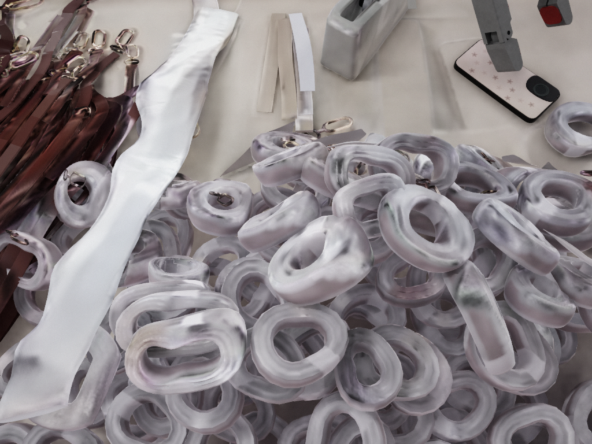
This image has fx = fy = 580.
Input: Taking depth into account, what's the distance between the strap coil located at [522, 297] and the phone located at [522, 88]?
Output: They're about 43.3 cm apart.
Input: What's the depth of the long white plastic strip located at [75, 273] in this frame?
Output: Somewhere near 67.6 cm.
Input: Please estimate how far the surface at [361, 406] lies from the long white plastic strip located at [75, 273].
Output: My estimate is 36.3 cm.
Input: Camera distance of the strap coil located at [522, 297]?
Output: The strap coil located at [522, 297] sits about 58.4 cm away.
